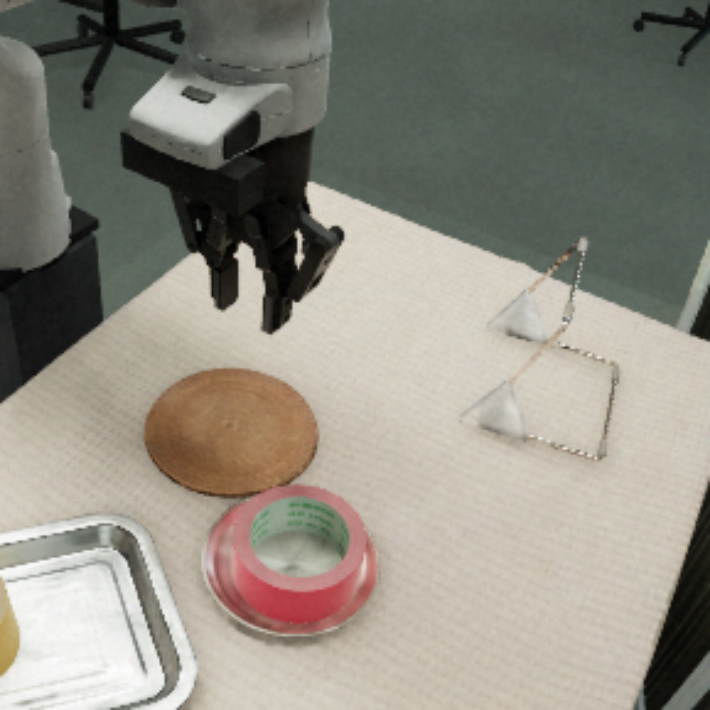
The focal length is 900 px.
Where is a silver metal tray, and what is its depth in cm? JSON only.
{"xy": [104, 617], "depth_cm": 62.9}
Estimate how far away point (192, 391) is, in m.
0.827
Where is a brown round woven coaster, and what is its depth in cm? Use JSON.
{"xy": [217, 436], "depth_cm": 78.5}
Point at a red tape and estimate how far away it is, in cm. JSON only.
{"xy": [291, 603], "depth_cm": 61.9}
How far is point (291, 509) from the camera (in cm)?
69.1
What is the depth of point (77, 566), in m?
0.665
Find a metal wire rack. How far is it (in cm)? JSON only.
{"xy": [514, 318], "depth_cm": 91.2}
